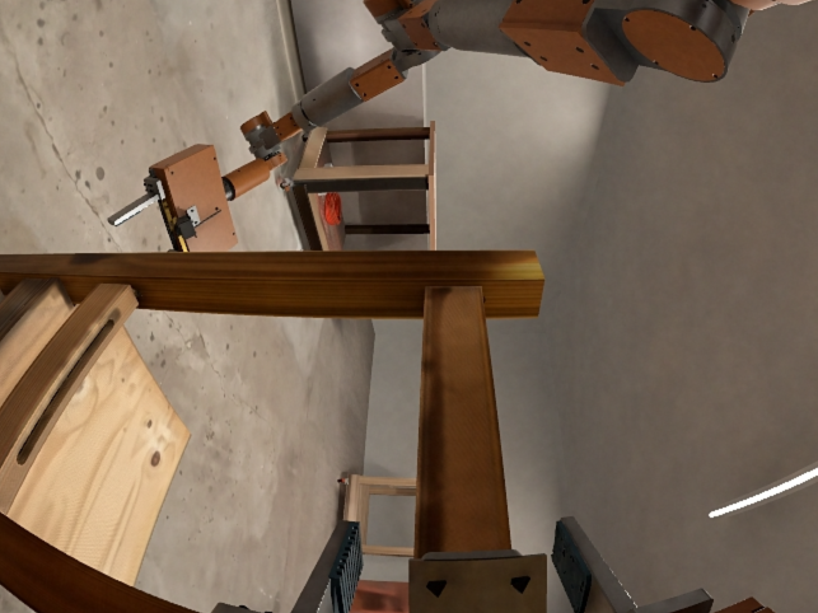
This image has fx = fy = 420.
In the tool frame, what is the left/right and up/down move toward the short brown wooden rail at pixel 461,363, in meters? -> Move the gripper 0.007m right and 0.062m up.
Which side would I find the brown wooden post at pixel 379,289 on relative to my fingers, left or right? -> Left, judging by the image.
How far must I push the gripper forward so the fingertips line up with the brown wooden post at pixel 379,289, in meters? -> That'd be 0.183m.
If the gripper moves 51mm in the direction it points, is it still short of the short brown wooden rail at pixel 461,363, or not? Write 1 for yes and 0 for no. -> 1
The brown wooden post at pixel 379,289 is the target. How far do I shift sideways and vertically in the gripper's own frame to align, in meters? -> It's 0.056m left and 0.111m up in the gripper's frame.
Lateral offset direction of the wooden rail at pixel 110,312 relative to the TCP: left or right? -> Left, that's it.
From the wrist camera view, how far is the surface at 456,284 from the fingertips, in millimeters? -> I'd put it at 213mm.
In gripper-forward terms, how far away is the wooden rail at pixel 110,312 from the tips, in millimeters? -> Looks like 151mm.
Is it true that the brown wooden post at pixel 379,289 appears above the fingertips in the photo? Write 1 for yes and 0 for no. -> 1.
